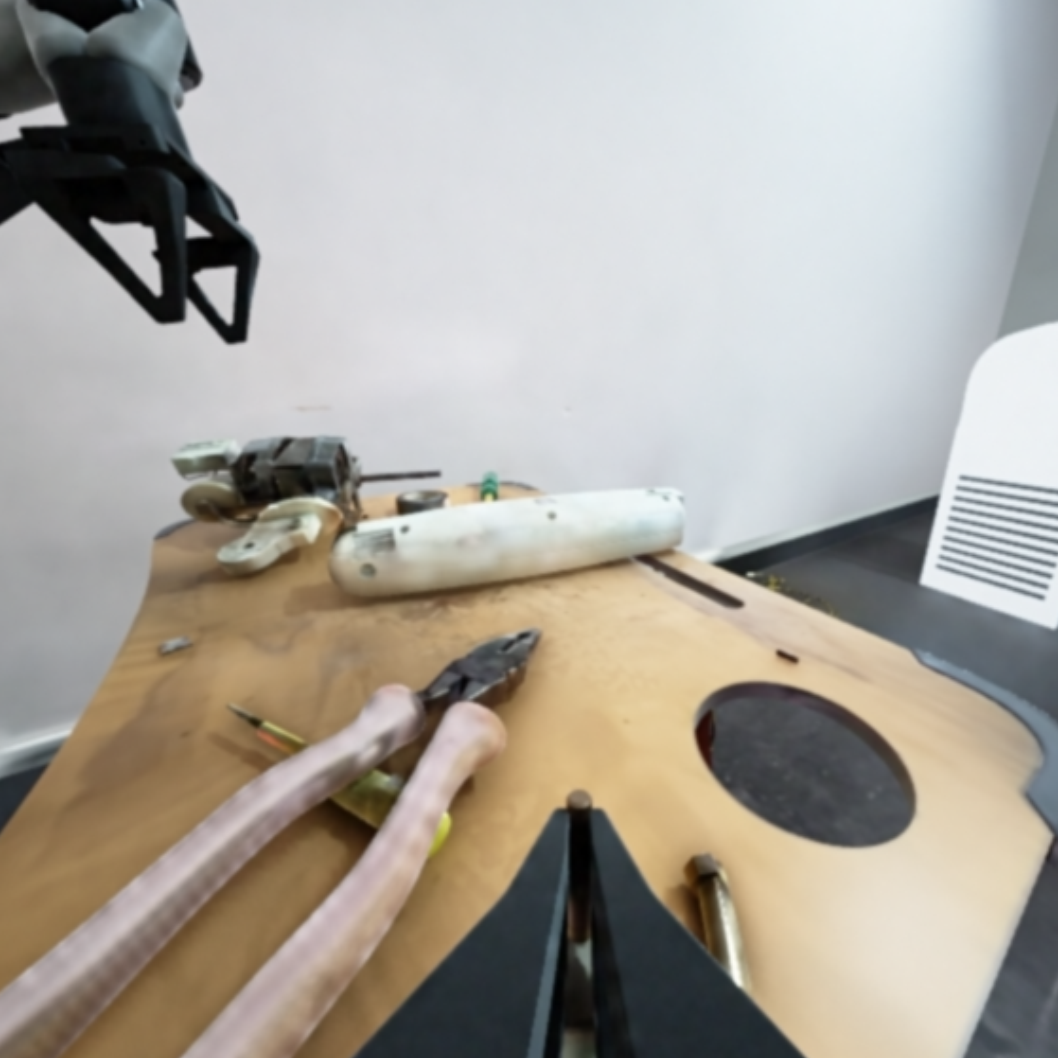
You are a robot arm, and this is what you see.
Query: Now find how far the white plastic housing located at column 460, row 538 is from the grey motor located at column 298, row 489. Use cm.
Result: 20.8 centimetres
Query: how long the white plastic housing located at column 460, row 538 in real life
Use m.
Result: 0.270 metres
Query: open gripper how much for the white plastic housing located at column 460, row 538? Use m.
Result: 0.059 metres
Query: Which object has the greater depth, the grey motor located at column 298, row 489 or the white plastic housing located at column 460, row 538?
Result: the grey motor
